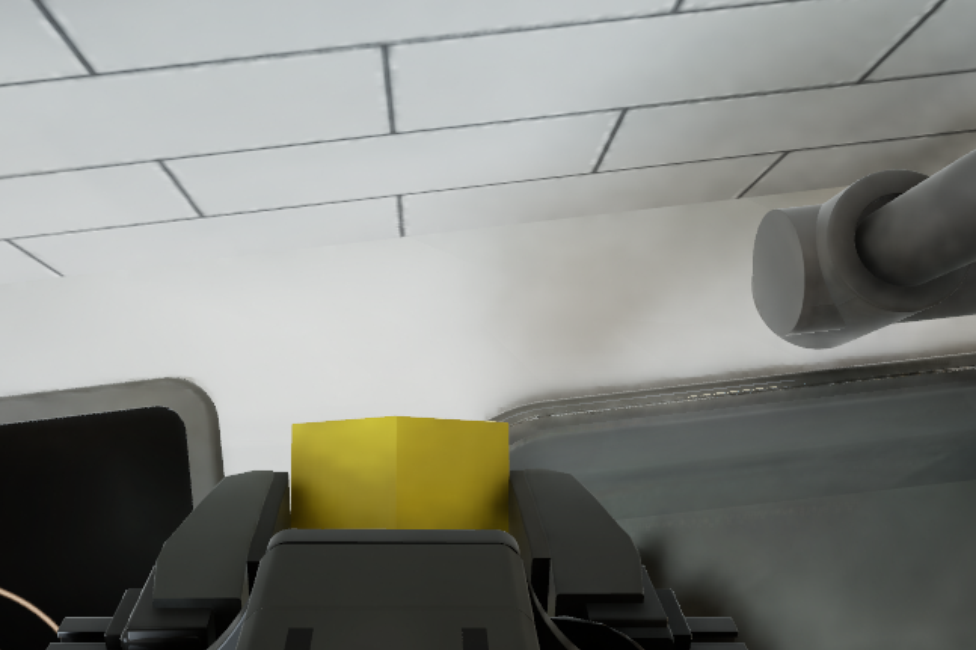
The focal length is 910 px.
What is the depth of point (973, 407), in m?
0.274
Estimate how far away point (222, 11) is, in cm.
13.9
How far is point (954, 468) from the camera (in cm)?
31.1
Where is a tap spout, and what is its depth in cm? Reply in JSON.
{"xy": [937, 231], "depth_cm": 18.3}
